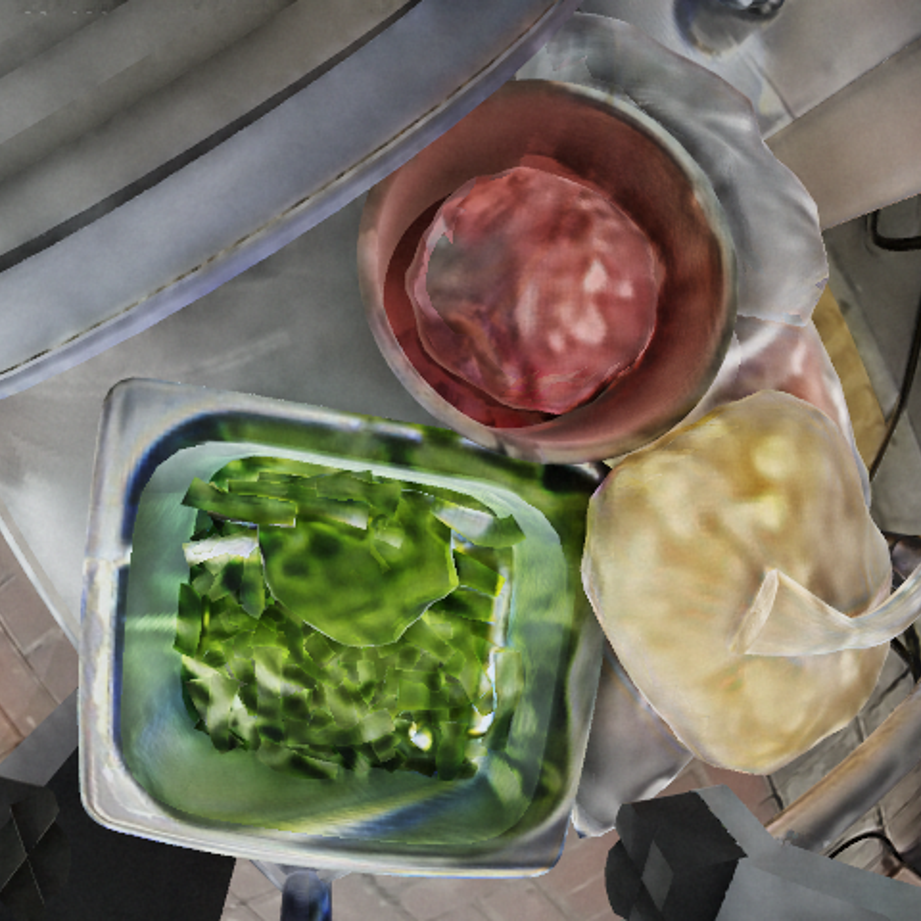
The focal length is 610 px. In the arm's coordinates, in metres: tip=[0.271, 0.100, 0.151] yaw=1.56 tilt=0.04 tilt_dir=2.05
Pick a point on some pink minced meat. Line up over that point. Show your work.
Pink minced meat: pixel (497, 315)
Spot straight below the gripper: (347, 597)
Gap right in the picture ~ 0.047 m
Gap up in the picture ~ 0.088 m
Picture right, in the arm's axes = (cos(yaw), sin(yaw)) = (cos(1.56), sin(1.56)) = (0.011, 1.000)
Picture up, in the arm's axes = (-sin(yaw), cos(yaw)) = (-1.000, 0.011)
Move = gap right * picture right + gap up * picture up = 0.047 * (0.011, 1.000) + 0.088 * (-1.000, 0.011) = (-0.087, 0.048) m
New position = tip + move = (0.271, 0.100) + (-0.087, 0.048) = (0.184, 0.148) m
Distance to move = sqrt((-0.087)**2 + 0.048**2) = 0.099 m
Lined up before moving (within 0.02 m)? 0.099 >= 0.02, so no
